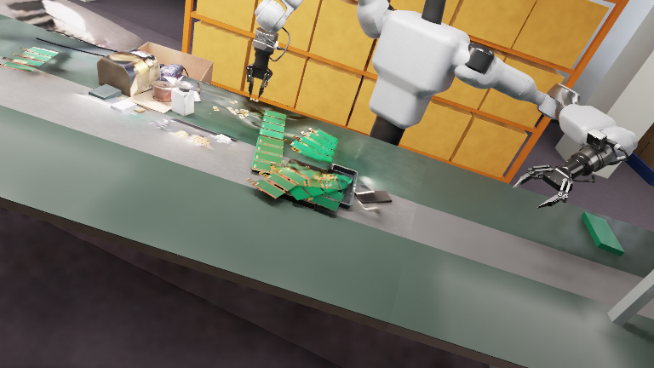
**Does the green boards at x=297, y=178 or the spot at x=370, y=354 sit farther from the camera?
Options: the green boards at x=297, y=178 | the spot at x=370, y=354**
the spot at x=370, y=354

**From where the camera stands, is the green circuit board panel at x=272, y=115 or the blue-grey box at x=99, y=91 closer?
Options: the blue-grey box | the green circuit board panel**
the blue-grey box

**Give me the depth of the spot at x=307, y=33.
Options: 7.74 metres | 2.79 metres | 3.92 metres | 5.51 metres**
2.79 metres

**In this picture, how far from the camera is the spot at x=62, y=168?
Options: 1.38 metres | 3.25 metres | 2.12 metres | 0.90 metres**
0.90 metres

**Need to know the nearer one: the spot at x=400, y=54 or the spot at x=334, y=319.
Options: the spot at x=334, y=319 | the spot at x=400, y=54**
the spot at x=400, y=54

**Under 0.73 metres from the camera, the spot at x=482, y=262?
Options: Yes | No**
No

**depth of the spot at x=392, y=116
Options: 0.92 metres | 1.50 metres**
1.50 metres

